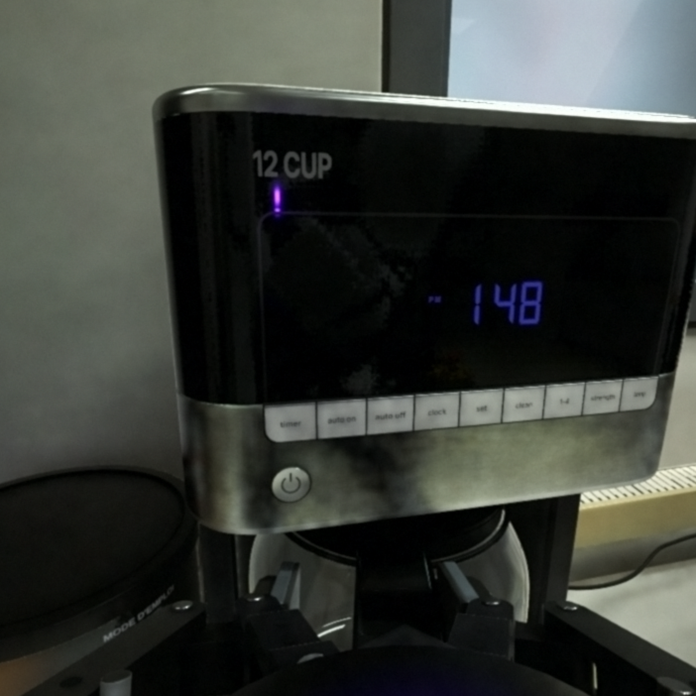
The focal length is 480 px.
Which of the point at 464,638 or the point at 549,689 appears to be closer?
the point at 549,689

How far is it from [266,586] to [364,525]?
55 mm

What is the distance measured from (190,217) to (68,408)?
0.299 metres

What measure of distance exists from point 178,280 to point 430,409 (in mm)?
89

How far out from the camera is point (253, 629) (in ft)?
0.331

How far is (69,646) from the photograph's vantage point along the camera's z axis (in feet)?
0.674

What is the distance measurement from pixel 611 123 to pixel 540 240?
4.1 cm

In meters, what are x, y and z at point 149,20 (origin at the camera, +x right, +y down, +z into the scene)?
(-0.132, -0.216, 0.330)

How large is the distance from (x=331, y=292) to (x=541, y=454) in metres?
0.098

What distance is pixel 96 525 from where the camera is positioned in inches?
10.72

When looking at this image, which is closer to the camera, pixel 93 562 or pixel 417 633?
pixel 417 633

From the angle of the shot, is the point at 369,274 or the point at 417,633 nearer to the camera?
the point at 417,633

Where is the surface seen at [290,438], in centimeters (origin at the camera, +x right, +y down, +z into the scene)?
(-1.8, 2.9, 14.9)

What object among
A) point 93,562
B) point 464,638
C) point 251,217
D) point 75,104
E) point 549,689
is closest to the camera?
point 549,689

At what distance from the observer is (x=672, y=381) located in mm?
188

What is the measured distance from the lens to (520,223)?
15.4 centimetres

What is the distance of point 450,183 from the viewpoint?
0.146 metres

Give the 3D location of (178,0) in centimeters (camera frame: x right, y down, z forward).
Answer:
(-11.3, -23.0, 33.1)

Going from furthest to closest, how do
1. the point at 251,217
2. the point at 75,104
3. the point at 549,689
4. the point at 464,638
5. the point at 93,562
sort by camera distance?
the point at 75,104 → the point at 93,562 → the point at 251,217 → the point at 464,638 → the point at 549,689

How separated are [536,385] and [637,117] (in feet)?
0.296

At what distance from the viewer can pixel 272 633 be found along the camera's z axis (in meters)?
0.098

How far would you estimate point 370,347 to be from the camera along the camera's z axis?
0.494 feet

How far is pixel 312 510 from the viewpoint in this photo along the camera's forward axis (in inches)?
6.20
